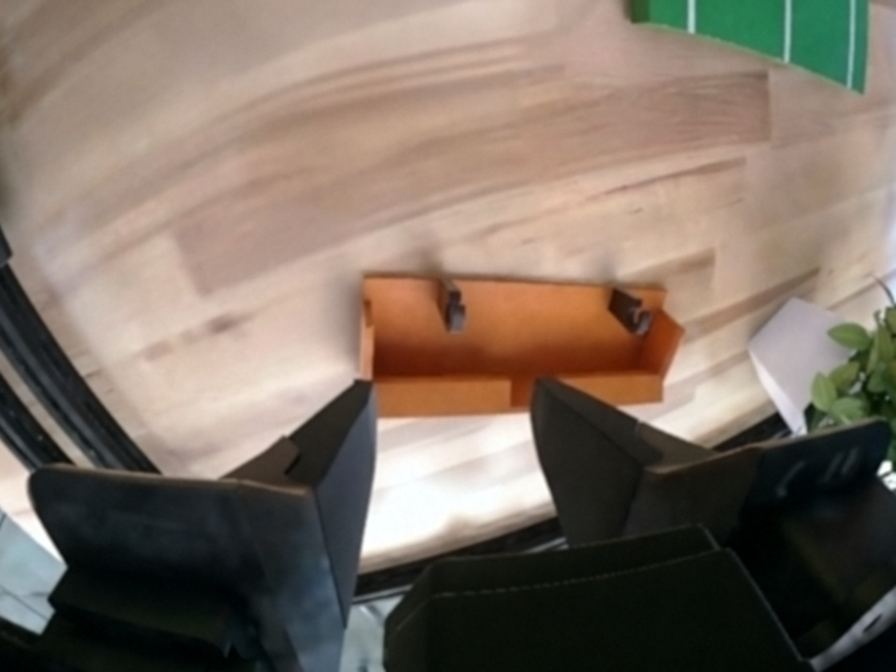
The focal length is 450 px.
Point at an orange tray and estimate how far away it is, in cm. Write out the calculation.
Pixel: (434, 319)
Opposite edges: (520, 414), (524, 280)
Apparent span = √((524 − 520)² + (414 − 280)²) = 134 px
Physical span ≈ 5.9 cm
Distance = focal length × physical span ÷ apparent span = 450 × 5.9 ÷ 134 = 19.8 cm
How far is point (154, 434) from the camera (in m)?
0.210
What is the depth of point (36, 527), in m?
0.242
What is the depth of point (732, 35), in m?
0.129
